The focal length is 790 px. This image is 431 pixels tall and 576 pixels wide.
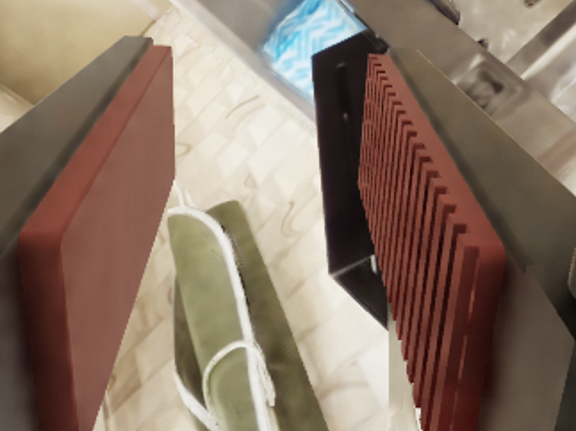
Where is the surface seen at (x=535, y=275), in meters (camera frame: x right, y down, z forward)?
(0.016, 0.004, 0.052)

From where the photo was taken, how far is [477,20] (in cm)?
45.7

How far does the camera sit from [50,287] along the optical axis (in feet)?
0.191

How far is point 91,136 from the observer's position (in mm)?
79

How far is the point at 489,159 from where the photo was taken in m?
0.074

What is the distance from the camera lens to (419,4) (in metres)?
0.283

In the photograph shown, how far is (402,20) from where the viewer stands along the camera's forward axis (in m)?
0.284

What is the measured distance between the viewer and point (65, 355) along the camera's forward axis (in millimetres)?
61

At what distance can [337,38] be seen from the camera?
45.7cm

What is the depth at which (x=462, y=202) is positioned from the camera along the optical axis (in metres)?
0.067
